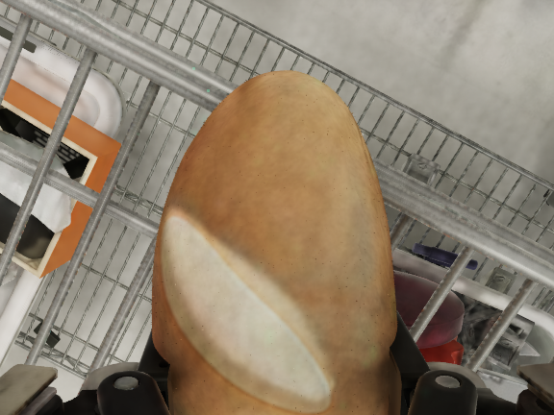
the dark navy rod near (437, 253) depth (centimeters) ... 76.9
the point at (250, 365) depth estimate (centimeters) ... 13.0
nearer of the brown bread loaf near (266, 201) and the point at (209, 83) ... brown bread loaf near (266, 201)
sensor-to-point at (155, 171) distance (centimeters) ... 93.1
